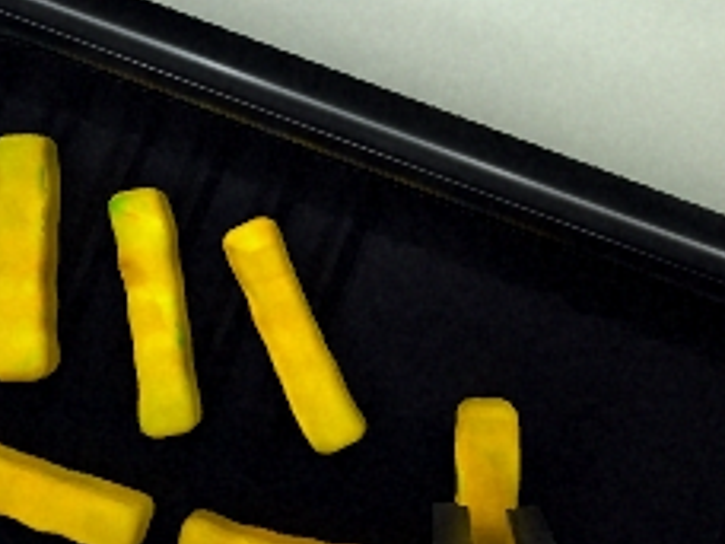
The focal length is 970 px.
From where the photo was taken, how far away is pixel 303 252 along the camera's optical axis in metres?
0.223

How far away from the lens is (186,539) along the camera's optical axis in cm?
21.8

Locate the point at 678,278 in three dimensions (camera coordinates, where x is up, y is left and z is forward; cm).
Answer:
(-0.1, -6.3, 19.0)

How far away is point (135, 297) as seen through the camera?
0.215 meters

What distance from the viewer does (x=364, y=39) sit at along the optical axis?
222 millimetres

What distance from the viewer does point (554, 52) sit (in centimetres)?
21.8

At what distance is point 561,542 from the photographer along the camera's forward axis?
0.729ft

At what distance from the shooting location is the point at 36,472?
22.0 cm

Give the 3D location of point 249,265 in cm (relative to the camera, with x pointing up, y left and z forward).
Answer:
(0.2, 2.4, 21.2)

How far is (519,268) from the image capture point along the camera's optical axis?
0.220 m

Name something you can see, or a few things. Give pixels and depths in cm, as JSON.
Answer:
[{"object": "yellow chip", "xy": [144, 246], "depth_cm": 21.4}]

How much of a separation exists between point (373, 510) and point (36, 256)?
93 mm
